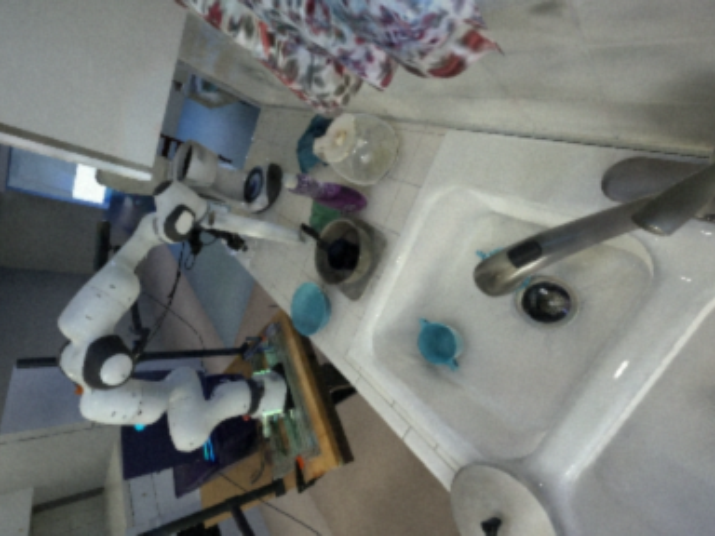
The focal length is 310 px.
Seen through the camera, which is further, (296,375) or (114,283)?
(296,375)

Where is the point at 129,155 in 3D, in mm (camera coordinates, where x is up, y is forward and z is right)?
(180, 457, -368)

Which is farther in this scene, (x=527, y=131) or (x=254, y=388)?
(x=254, y=388)

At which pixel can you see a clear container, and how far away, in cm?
(362, 142), 66.7 cm

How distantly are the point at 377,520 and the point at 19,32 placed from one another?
7.319ft

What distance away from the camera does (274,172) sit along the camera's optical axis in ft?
3.544

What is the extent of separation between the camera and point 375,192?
793 millimetres

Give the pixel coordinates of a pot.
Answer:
(321, 261)

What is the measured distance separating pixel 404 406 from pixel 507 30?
62.2cm

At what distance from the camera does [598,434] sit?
1.644ft

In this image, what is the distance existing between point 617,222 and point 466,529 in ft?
1.699

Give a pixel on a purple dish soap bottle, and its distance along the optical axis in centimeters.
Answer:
(300,181), 65.8 centimeters

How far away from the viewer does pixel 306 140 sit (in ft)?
3.115

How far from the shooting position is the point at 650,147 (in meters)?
0.479

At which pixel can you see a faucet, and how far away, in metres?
(507, 263), 0.377 metres

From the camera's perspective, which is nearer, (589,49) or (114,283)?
(589,49)

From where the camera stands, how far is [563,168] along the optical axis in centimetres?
54.1

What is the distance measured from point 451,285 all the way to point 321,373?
63.4cm

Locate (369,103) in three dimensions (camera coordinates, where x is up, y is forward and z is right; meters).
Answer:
(0.385, 0.746, 0.018)

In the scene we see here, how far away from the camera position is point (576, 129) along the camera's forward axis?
1.700ft

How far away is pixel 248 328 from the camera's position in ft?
9.447
